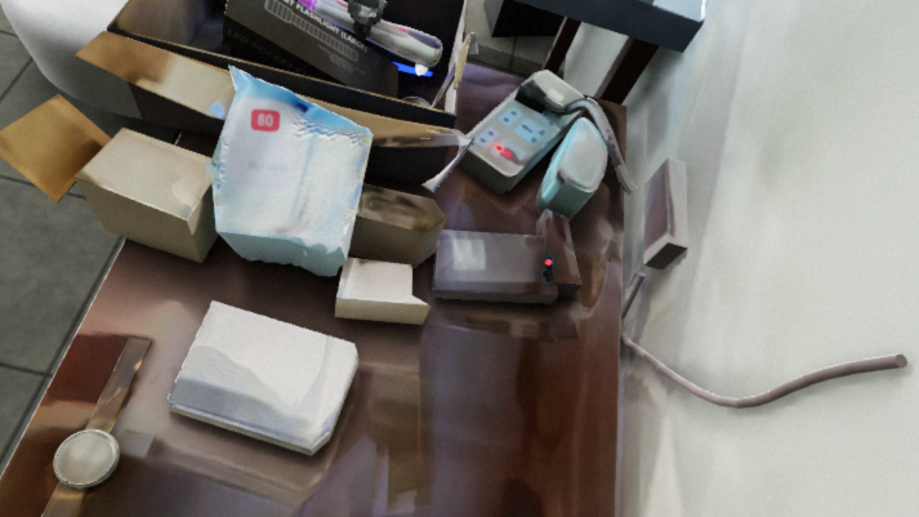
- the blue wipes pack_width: 5 inches
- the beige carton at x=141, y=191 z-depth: 20 inches
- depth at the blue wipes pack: 21 inches
